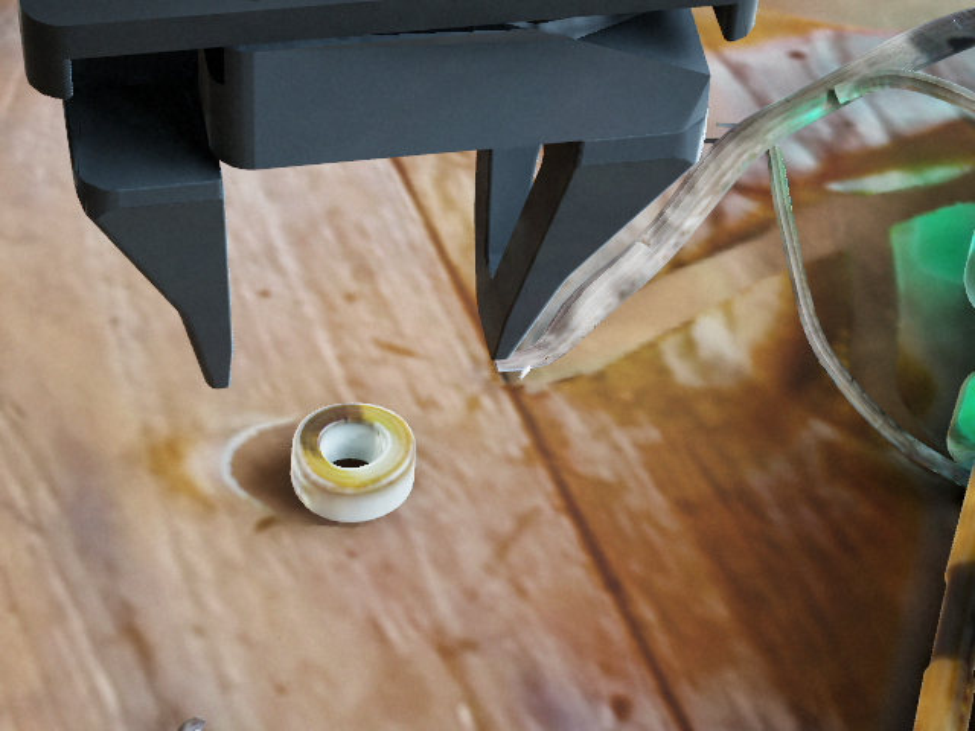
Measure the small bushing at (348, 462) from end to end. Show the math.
Actual span ≈ 2.1 cm
Endpoints: (291, 462), (413, 462)
Apparent span = 413 − 291 = 122 px
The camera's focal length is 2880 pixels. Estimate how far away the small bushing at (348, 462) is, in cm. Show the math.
Depth = focal length × actual span / apparent span = 2880 × 2.1 / 122 = 49.6 cm
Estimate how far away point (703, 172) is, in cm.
53.6
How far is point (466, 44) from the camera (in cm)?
39.5
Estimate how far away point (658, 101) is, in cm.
40.7
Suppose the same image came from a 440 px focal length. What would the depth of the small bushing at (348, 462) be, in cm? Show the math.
Depth = focal length × actual span / apparent span = 440 × 2.1 / 122 = 7.6 cm
